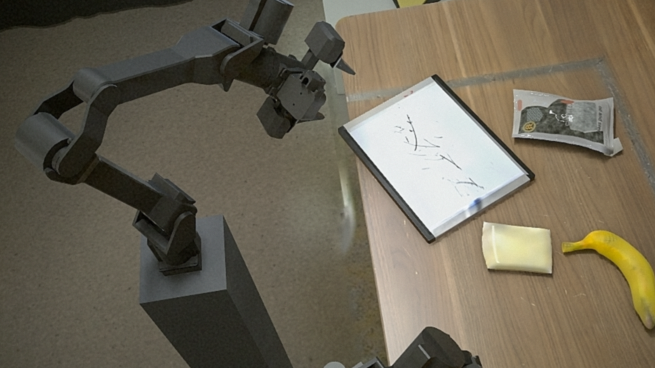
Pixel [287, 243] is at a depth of 2.2 meters.
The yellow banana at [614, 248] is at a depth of 1.1 meters.
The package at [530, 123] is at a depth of 1.2 meters.
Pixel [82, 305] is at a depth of 2.2 meters.
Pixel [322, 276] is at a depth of 2.1 meters.
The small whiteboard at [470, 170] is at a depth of 1.2 meters.
